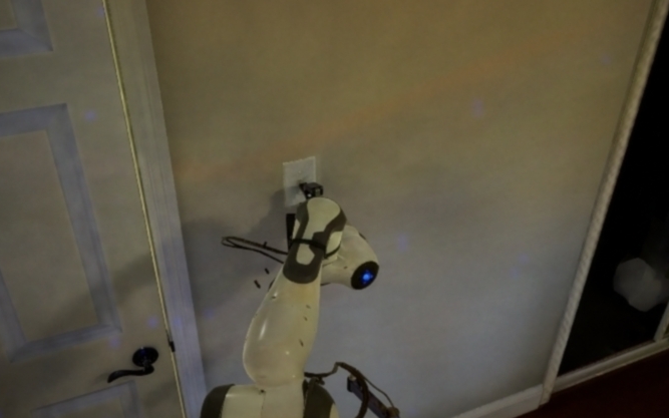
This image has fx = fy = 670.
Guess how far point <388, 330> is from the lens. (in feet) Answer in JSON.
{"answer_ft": 6.7}

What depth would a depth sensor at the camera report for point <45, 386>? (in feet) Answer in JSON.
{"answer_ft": 5.4}

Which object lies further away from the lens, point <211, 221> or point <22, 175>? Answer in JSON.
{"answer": "point <211, 221>"}

